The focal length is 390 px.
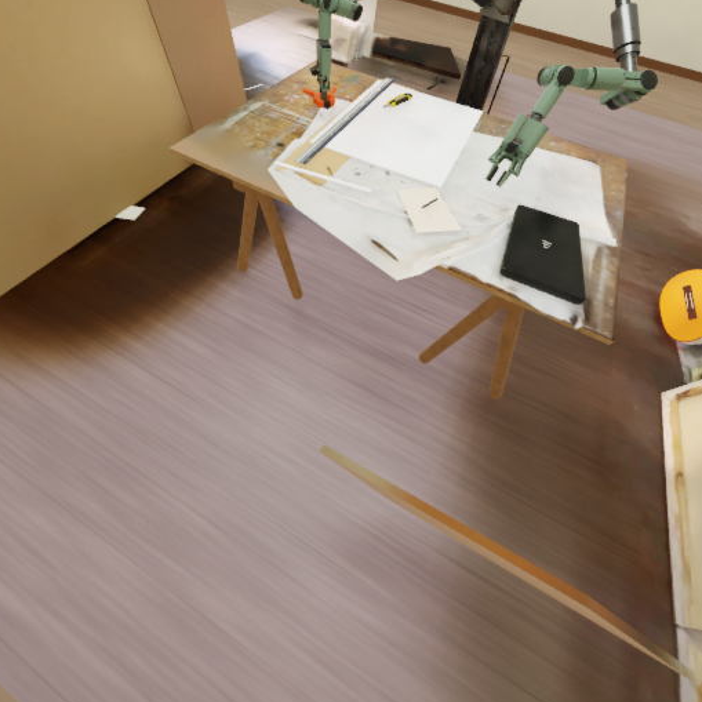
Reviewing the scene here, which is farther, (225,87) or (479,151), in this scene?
(225,87)

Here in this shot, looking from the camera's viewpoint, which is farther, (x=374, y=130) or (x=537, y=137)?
(x=374, y=130)

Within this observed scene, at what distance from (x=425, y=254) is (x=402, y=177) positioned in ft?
1.270

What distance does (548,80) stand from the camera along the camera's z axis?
3.248 ft

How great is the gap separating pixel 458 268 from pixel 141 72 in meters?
1.953

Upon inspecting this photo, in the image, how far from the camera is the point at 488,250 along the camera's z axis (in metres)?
1.128

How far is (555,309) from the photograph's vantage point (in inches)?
40.80

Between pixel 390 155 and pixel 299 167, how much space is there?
1.146 feet

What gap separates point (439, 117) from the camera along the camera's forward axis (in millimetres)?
1491

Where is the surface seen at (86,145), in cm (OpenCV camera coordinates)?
(-127.1, -99.9, 172.6)

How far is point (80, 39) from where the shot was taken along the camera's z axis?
1.485 metres

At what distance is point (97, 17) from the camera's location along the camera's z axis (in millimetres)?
1491

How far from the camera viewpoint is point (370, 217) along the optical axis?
115.7 centimetres

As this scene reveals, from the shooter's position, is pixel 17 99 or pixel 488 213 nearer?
pixel 488 213

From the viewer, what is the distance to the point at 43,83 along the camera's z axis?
57.57 inches

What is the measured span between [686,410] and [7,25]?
3.101 m

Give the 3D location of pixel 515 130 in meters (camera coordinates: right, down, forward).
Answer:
(0.499, -0.670, 1.045)
